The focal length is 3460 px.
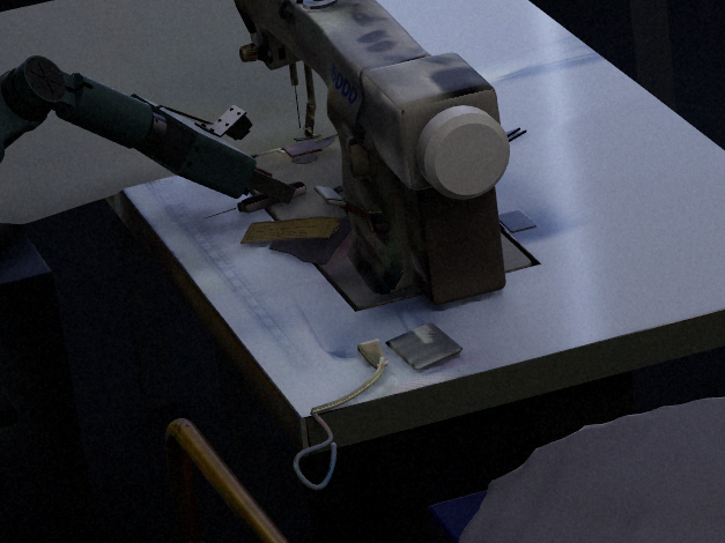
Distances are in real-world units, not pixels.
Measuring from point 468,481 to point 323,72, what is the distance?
1.347 ft

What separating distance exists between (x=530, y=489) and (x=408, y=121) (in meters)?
0.348

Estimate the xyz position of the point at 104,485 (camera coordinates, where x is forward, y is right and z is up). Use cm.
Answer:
(455.9, -34.0, -28.3)

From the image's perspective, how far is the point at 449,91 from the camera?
303.4cm

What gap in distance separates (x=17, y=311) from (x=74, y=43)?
0.498 metres

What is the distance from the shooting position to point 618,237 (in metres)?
3.241

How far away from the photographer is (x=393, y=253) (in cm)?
317.9

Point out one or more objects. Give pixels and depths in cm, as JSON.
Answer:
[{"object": "sewing machine hand wheel", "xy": [463, 161], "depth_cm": 300.1}, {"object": "grey purple scrap", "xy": [306, 253], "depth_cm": 329.1}]

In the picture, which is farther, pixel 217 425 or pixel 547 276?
pixel 217 425

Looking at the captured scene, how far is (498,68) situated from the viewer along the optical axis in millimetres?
3687

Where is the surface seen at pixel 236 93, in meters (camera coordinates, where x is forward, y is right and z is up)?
(3.697, -0.135, 0.191)

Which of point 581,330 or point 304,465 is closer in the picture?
point 581,330

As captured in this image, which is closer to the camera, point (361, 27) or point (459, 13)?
point (361, 27)

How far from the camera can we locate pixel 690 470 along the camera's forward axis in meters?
2.856

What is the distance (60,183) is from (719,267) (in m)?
0.753

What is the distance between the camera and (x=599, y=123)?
350.7cm

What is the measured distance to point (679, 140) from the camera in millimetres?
3439

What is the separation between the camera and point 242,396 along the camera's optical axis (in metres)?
4.223
